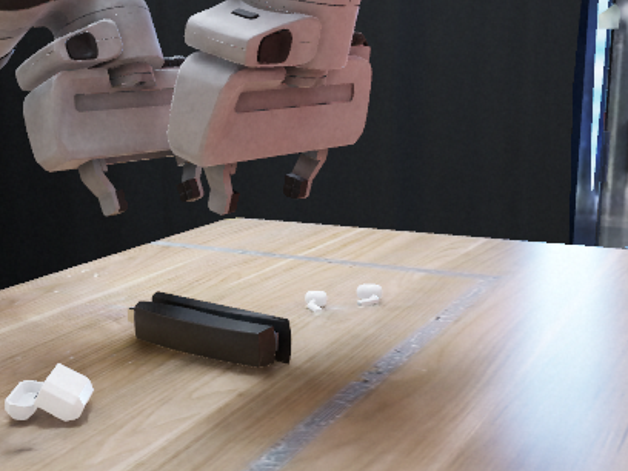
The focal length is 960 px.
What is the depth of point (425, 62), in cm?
241.7
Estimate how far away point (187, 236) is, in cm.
133.6
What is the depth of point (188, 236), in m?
1.33
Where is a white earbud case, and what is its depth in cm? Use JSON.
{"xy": [71, 399], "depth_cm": 66.8}
